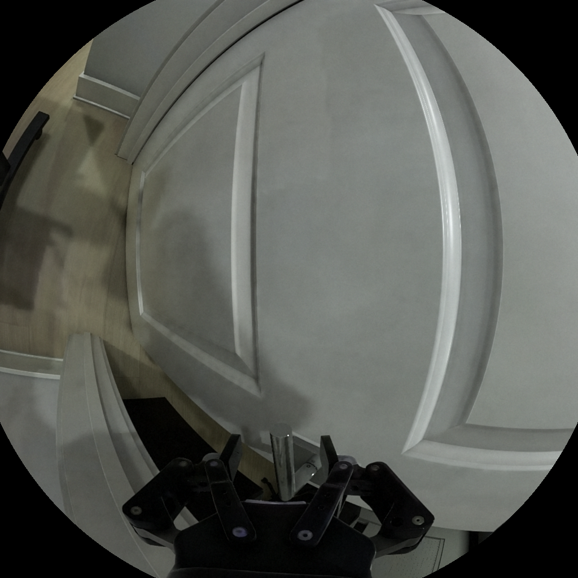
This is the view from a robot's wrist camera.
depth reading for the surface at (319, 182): 17.3cm
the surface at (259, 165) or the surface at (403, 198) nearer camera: the surface at (403, 198)
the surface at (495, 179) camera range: 8.8cm
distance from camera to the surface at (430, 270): 12.7cm
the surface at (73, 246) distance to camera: 54.9cm
